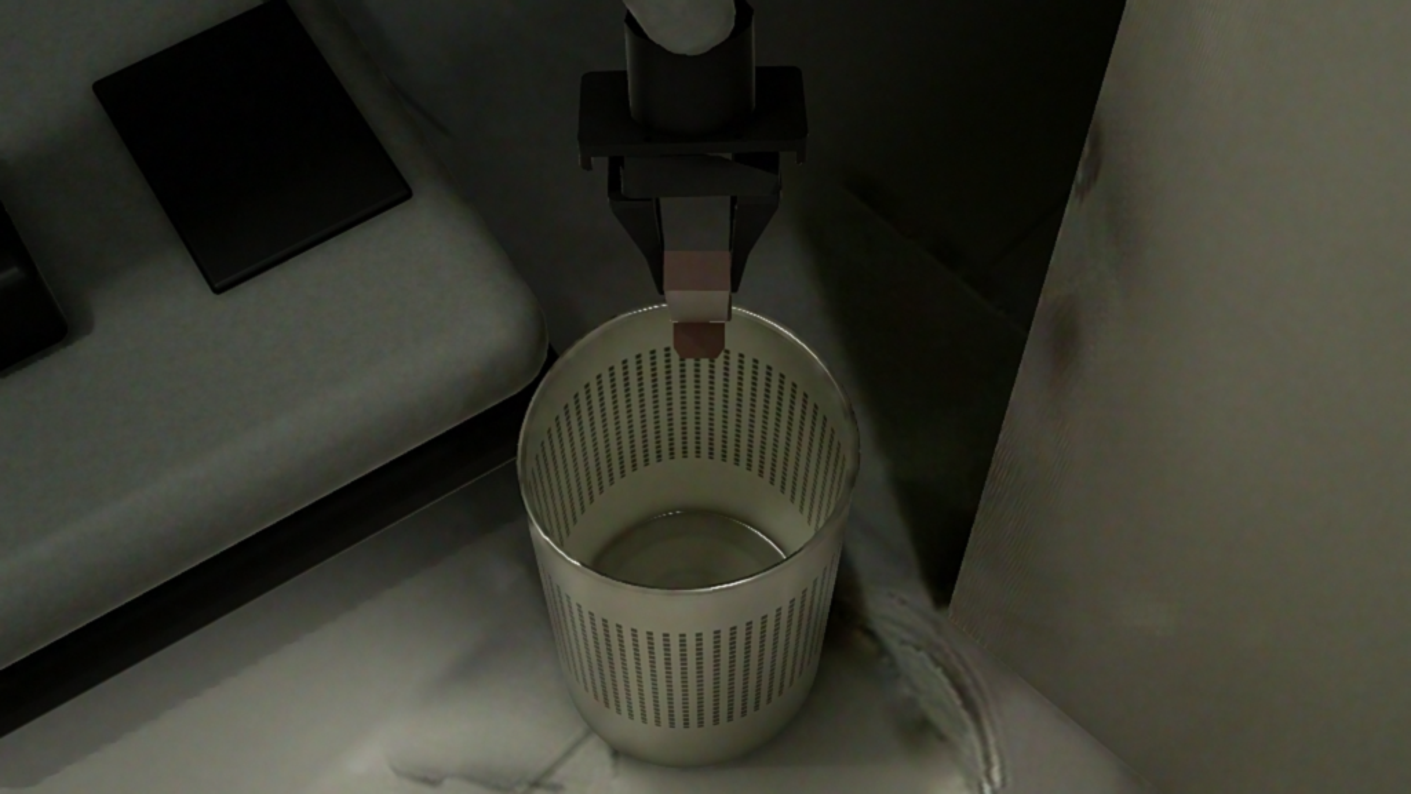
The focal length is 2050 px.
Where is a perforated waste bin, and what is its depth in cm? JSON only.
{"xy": [673, 523], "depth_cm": 150.3}
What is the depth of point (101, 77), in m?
1.437
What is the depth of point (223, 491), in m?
1.301
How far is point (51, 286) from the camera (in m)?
1.358
